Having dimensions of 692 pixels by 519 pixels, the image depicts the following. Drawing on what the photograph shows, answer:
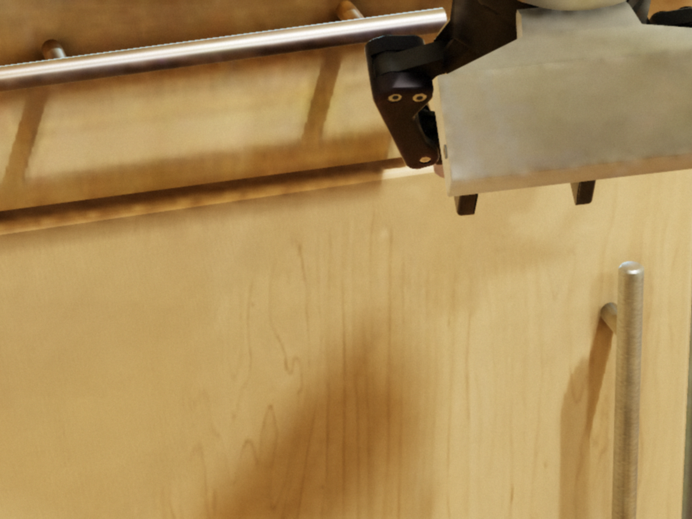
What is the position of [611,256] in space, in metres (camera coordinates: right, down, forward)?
(0.124, -0.001, 1.147)

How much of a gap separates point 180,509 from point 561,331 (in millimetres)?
198

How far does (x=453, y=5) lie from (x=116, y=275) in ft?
0.751

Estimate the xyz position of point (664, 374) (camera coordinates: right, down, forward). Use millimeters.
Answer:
(154, 56, 1185)

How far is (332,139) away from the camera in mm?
1081

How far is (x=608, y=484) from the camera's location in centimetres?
120.4

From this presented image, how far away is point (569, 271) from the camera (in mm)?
1144

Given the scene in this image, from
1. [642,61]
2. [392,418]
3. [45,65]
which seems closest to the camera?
[642,61]

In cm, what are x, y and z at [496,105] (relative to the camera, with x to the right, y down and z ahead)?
(5.2, -5.3, 84.4)

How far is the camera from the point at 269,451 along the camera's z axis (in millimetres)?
1140

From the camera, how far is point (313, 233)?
1096 millimetres

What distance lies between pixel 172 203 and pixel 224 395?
101 millimetres

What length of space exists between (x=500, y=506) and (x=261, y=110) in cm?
25.0

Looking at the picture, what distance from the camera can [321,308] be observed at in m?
1.114

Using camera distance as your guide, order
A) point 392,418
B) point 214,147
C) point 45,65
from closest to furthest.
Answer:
point 45,65 → point 214,147 → point 392,418

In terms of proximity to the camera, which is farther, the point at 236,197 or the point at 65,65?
the point at 236,197

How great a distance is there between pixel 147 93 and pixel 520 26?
23.6 centimetres

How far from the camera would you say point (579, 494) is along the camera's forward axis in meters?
1.202

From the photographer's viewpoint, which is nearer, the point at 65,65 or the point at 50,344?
the point at 65,65

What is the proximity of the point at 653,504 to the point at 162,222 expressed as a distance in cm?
30.8

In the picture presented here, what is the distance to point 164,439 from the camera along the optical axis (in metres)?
1.121

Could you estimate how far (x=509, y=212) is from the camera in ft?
3.676

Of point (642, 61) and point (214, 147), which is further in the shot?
point (214, 147)
